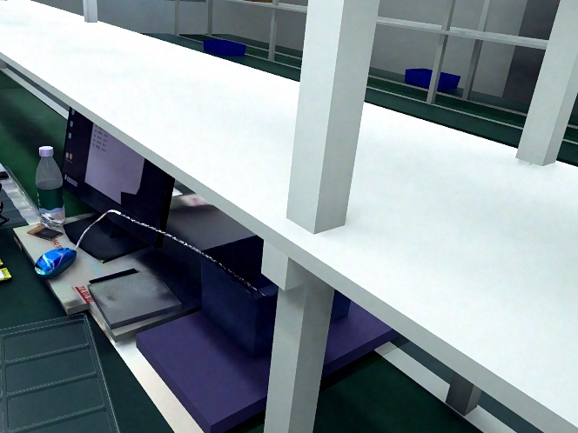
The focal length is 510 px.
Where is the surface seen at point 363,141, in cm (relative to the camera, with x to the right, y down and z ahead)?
(12.1, -12.3, 83.9)

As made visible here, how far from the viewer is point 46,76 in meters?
1.06

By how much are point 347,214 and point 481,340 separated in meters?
0.22

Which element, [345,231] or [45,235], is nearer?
[345,231]

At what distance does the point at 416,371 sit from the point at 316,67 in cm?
84.9

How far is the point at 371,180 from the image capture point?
2.207 ft

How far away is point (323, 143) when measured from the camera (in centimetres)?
47.6

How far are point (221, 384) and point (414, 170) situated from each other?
21.79 inches

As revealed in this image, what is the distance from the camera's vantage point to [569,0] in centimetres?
72.5

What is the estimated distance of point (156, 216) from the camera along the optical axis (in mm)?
1228

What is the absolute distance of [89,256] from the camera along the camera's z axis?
1346 mm

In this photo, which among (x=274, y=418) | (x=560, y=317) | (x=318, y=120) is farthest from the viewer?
(x=274, y=418)

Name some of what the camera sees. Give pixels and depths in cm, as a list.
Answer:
- clear water bottle (46,186): 140.2 cm
- flat grey box (129,293): 118.9 cm
- blue mouse (59,262): 124.7 cm

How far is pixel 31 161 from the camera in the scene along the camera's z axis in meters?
2.04

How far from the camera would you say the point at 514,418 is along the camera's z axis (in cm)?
103.0

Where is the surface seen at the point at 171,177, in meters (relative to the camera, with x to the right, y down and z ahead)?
(-0.277, -0.091, 1.196)

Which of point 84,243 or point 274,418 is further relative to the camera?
point 84,243

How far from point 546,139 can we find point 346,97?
0.47 meters
